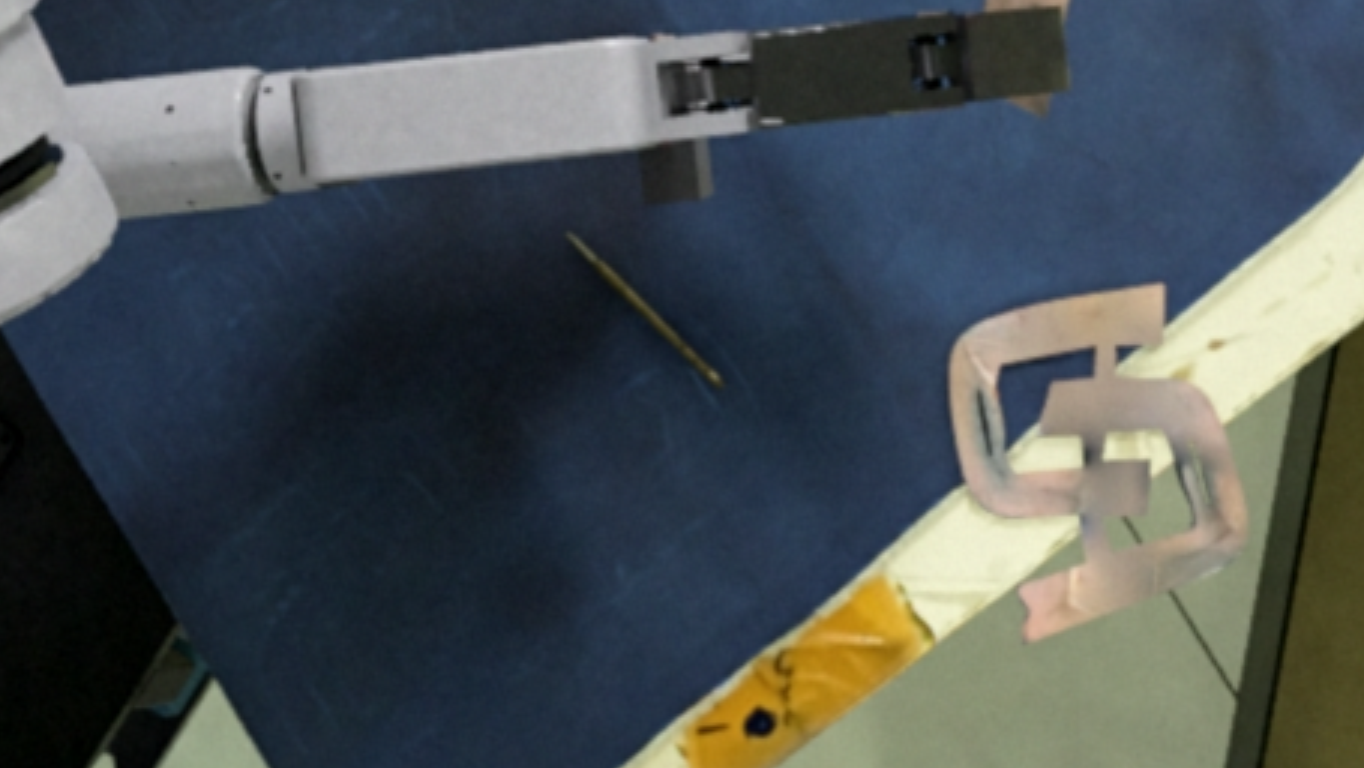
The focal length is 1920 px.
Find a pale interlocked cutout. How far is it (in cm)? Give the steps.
Location: (1122, 325)
Edge pixels: (1041, 303), (1145, 599)
Apparent size = √((1145 - 1041)² + (599 - 303)²) = 314 px
Actual size ≈ 13.5 cm
Distance = focal length · actual size / apparent size = 1920 · 13.5 / 314 = 82.5 cm
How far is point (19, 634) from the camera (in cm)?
135.7
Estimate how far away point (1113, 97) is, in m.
0.873
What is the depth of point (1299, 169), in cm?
85.9
